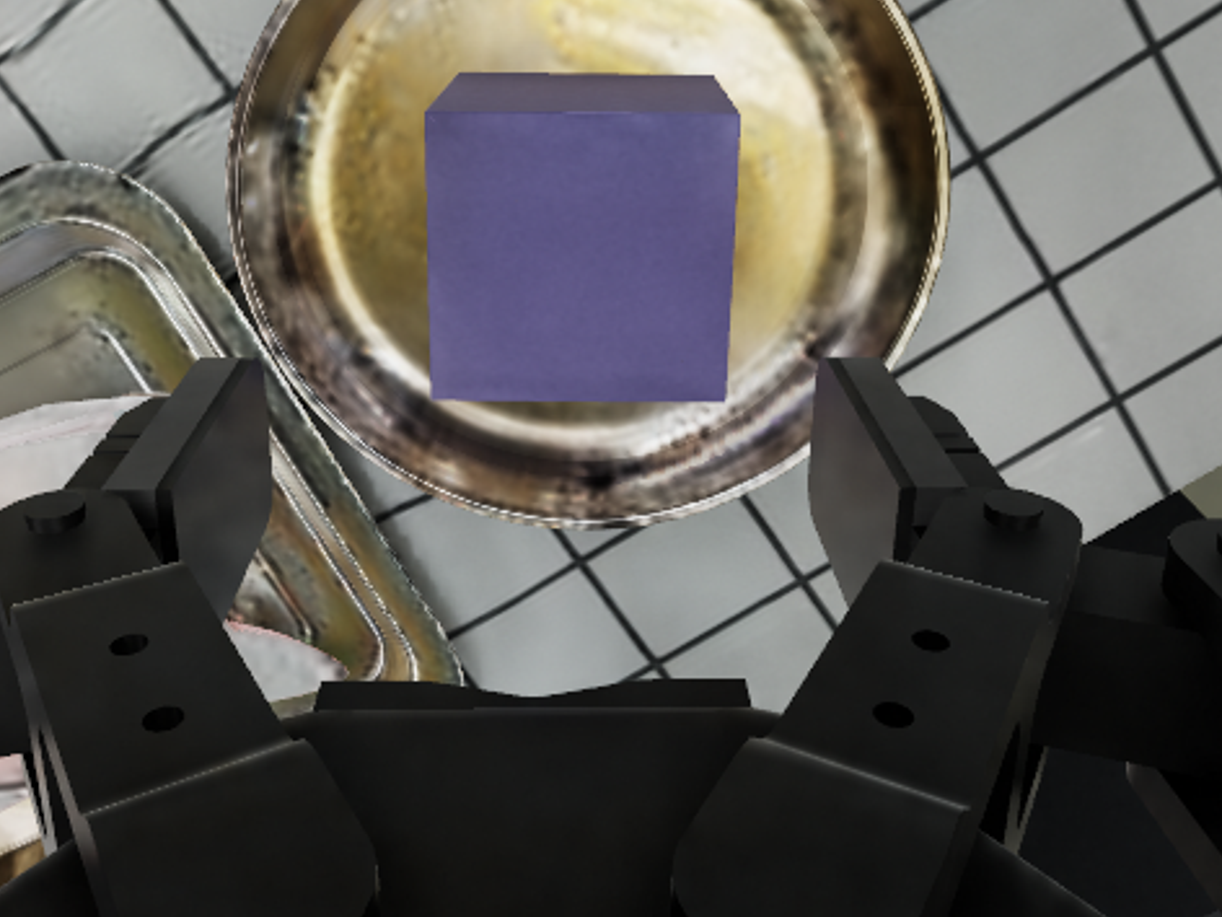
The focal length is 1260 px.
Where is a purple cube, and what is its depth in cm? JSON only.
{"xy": [640, 224], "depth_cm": 20.7}
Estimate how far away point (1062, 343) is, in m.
0.328
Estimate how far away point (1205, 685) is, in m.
0.105
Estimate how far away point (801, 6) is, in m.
0.245
